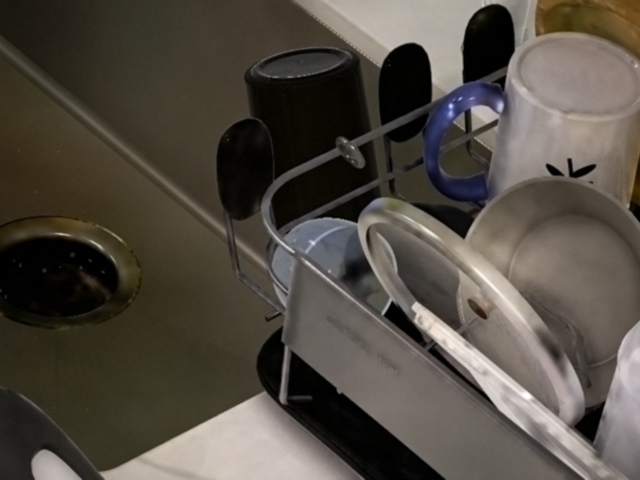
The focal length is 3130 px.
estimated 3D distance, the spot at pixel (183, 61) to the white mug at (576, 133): 0.53 metres
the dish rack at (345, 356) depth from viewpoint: 1.63 metres
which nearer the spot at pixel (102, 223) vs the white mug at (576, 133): The white mug at (576, 133)
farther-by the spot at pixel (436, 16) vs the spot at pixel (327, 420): 0.32 metres
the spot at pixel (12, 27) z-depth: 2.32 metres
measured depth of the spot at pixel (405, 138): 1.78 metres
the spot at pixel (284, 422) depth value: 1.72 metres
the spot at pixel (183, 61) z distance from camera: 2.17 metres
